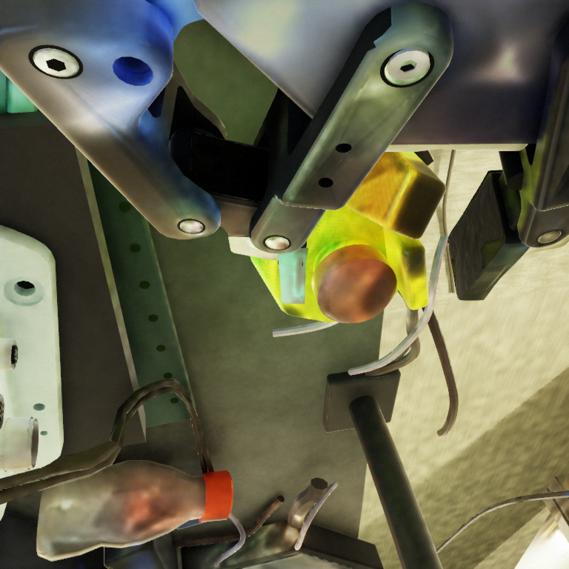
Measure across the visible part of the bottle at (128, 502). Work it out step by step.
Actual size ≈ 13.5 cm
Edge pixels: (37, 520), (232, 483)
Apparent size = sqrt((232 - 37)^2 + (520 - 483)^2) = 198 px
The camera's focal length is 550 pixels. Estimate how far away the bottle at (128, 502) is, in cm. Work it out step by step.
Depth = focal length * actual size / apparent size = 550 * 13.5 / 198 = 37.5 cm
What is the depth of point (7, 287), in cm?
24.0
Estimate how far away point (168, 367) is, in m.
0.356
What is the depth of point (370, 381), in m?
0.409
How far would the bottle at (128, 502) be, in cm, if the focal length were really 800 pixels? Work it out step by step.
Depth = focal length * actual size / apparent size = 800 * 13.5 / 198 = 54.5 cm
